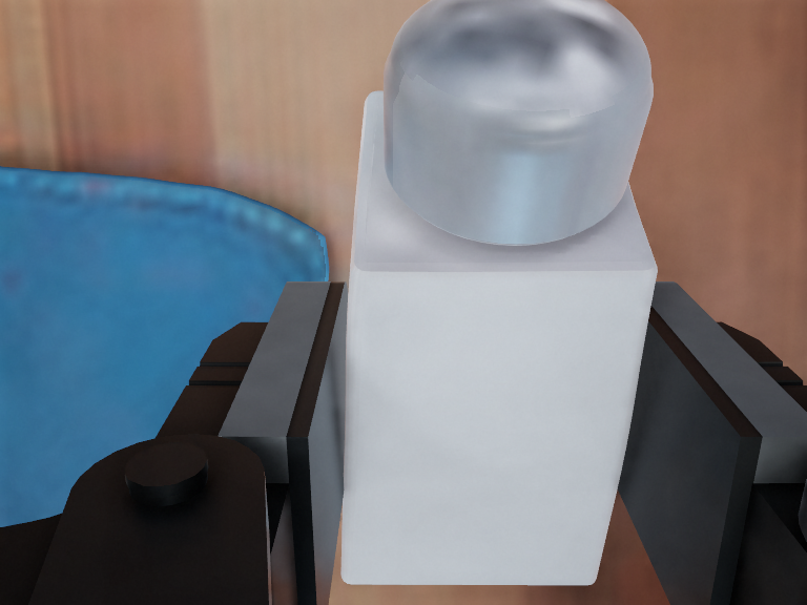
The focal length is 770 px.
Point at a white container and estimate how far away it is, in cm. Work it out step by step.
Position in the image: (518, 311)
Edge pixels: (349, 289), (652, 296)
Size in the image = √((652 − 349)² + (296 − 289)²) = 303 px
Actual size ≈ 2.6 cm
Distance = focal length × actual size ÷ size in the image = 770 × 2.6 ÷ 303 = 6.6 cm
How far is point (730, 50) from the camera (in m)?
0.15
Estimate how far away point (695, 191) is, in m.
0.15
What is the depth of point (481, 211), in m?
0.06
